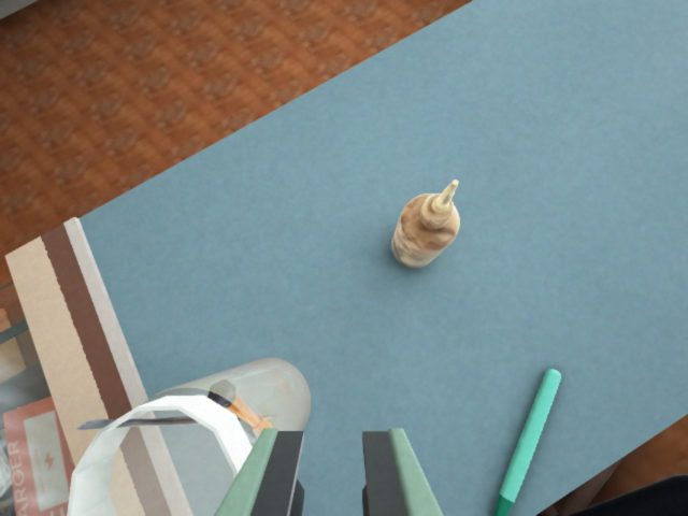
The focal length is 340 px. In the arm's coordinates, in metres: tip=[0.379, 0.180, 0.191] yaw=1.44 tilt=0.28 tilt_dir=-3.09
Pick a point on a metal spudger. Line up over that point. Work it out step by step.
Metal spudger: pixel (167, 420)
Spot straight below the gripper: (351, 378)
Offset right in the image ≈ -0.078 m
Offset up in the image ≈ 0.000 m
Image right, in the arm's axes = (cos(yaw), sin(yaw)) = (cos(1.44), sin(1.44)) = (0.130, 0.991)
Image up, in the arm's axes = (-sin(yaw), cos(yaw)) = (-0.991, 0.130)
Move = offset right × image right + offset up × image up = -0.078 × (0.130, 0.991) + 0.000 × (-0.991, 0.130) = (-0.010, -0.077) m
Goal = tip + move = (0.379, 0.180) + (-0.010, -0.077) = (0.369, 0.103) m
Distance to move = √((-0.010)² + (-0.077)²) = 0.078 m
Lined up to begin with (within 0.02 m)? 0.078 ≥ 0.02, so no
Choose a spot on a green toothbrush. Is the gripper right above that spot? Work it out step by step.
Green toothbrush: pixel (547, 392)
Spot straight below the gripper: (351, 378)
Offset right in the image ≈ 0.147 m
Offset up in the image ≈ -0.008 m
Image right, in the arm's axes = (cos(yaw), sin(yaw)) = (cos(1.44), sin(1.44)) = (0.130, 0.991)
Image up, in the arm's axes = (-sin(yaw), cos(yaw)) = (-0.991, 0.130)
Move = offset right × image right + offset up × image up = 0.147 × (0.130, 0.991) + (-0.008) × (-0.991, 0.130) = (0.027, 0.145) m
Goal = tip + move = (0.379, 0.180) + (0.027, 0.145) = (0.406, 0.325) m
Distance to move = √(0.027² + 0.145²) = 0.147 m
Lined up (within 0.02 m)? 0.147 ≥ 0.02, so no
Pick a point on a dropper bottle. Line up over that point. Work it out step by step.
Dropper bottle: pixel (405, 246)
Spot straight below the gripper: (351, 378)
Offset right in the image ≈ 0.039 m
Offset up in the image ≈ 0.094 m
Image right, in the arm's axes = (cos(yaw), sin(yaw)) = (cos(1.44), sin(1.44)) = (0.130, 0.991)
Image up, in the arm's axes = (-sin(yaw), cos(yaw)) = (-0.991, 0.130)
Move = offset right × image right + offset up × image up = 0.039 × (0.130, 0.991) + 0.094 × (-0.991, 0.130) = (-0.088, 0.051) m
Goal = tip + move = (0.379, 0.180) + (-0.088, 0.051) = (0.291, 0.231) m
Distance to move = √((-0.088)² + 0.051²) = 0.102 m
Lined up to begin with (within 0.02 m)? 0.102 ≥ 0.02, so no
